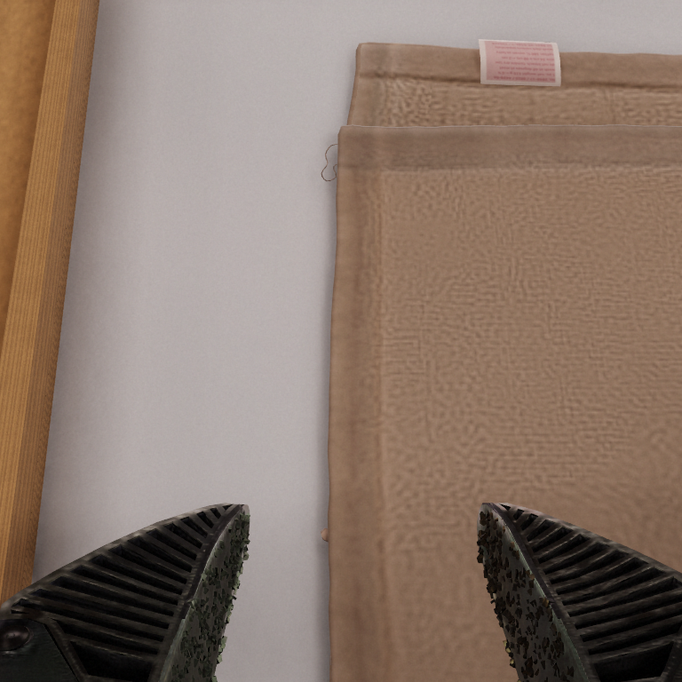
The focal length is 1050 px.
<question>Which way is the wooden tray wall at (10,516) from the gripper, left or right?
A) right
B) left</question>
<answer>B</answer>
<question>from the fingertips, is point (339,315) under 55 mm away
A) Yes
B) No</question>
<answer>B</answer>
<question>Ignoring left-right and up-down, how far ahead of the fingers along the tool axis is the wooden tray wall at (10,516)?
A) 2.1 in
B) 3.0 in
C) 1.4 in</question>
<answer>C</answer>
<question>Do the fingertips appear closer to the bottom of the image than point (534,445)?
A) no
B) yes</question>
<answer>B</answer>
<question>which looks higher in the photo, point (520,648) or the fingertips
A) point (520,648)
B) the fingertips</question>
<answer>B</answer>
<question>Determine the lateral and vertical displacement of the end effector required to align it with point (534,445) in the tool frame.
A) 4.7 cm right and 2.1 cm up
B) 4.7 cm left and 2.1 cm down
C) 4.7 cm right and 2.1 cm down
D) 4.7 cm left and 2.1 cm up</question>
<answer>C</answer>
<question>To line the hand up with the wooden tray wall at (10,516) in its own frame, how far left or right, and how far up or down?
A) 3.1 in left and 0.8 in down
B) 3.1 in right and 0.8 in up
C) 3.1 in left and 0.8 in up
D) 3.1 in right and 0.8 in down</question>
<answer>A</answer>
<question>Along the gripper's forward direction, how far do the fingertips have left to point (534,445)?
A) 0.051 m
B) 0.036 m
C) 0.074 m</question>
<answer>C</answer>
